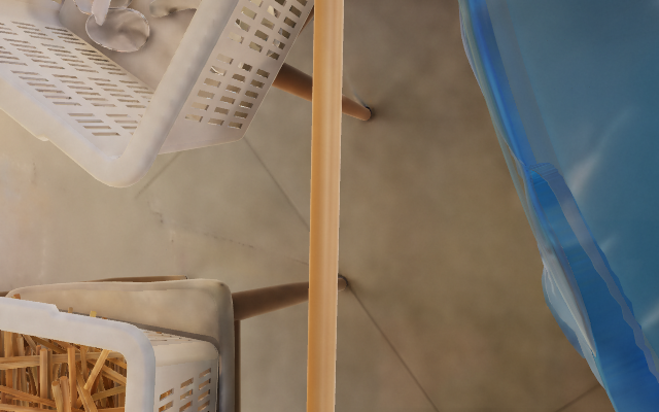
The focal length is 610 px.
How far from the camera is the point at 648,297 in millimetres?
241

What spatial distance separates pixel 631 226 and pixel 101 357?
0.538 meters

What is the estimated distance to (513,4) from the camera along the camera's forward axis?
267 mm

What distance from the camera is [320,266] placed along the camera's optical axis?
0.447ft

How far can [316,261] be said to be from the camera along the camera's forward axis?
13.7 cm

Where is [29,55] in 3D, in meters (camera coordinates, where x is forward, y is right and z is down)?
(0.662, -0.326, -0.164)

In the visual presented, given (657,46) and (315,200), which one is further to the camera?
(657,46)

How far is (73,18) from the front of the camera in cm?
78.8

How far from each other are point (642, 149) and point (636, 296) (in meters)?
0.058

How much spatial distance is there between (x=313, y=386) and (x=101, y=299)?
700mm

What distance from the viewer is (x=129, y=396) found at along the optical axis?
509mm

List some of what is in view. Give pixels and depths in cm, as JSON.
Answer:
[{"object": "wooden chair", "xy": [199, 315], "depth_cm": 70.9}, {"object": "white ladle", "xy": [130, 36], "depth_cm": 74.7}]

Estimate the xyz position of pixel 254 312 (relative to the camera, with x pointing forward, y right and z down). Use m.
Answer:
(0.791, -0.097, 0.138)

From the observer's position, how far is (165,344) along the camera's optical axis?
60.3cm

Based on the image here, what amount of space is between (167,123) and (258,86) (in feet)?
0.689

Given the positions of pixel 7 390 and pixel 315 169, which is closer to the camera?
pixel 315 169

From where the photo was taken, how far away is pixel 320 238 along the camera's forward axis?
0.449 feet

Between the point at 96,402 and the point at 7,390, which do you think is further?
the point at 96,402
